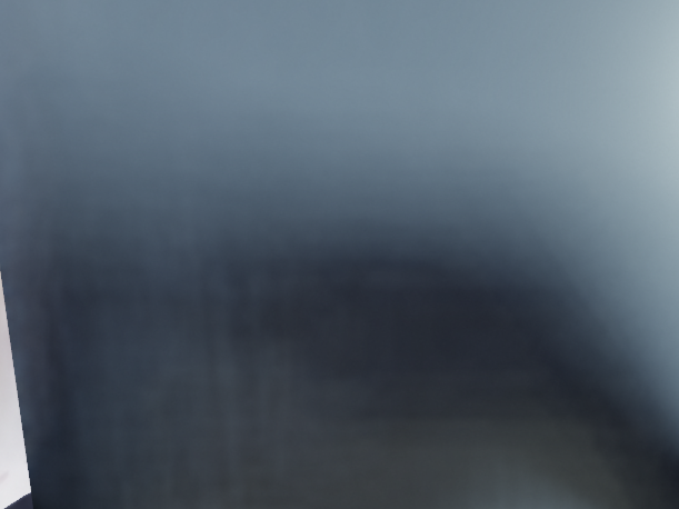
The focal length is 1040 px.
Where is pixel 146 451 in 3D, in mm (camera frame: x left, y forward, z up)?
(18, 99, -19)

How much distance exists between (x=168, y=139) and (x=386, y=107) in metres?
0.018

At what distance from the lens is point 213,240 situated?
9.0 centimetres

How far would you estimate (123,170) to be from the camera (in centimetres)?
8.8

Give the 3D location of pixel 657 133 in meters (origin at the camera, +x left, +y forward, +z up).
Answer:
(-0.026, 0.085, 0.010)

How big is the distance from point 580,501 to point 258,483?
1.21 inches

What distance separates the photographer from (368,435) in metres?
0.097

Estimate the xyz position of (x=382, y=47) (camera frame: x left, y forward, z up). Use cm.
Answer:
(-0.3, 8.3, 1.6)

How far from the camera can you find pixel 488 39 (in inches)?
3.23

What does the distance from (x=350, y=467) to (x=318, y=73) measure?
1.50 inches

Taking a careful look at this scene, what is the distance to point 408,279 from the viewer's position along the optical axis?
0.091 meters

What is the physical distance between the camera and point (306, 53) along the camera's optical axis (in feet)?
0.273

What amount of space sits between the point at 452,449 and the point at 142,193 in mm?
37

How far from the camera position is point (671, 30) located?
0.267ft

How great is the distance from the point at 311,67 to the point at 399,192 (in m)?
0.013

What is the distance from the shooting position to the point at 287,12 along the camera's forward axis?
0.082 meters

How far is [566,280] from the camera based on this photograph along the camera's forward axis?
0.090 metres
